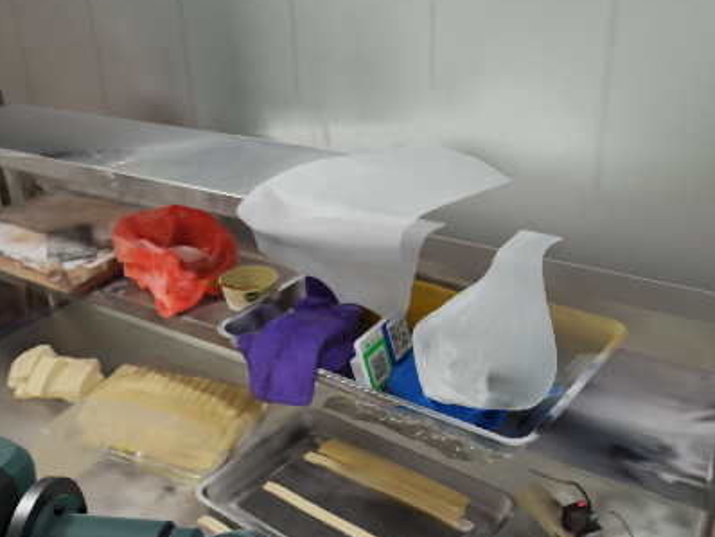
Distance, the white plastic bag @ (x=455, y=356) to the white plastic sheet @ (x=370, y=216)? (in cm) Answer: It's about 23 cm.
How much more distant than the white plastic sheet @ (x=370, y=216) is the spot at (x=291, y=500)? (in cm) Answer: by 33 cm
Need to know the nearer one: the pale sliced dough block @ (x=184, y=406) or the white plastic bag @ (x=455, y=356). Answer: The white plastic bag is closer.
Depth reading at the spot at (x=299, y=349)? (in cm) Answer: Roughly 127 cm.
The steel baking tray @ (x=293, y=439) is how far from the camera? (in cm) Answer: That's 167 cm.
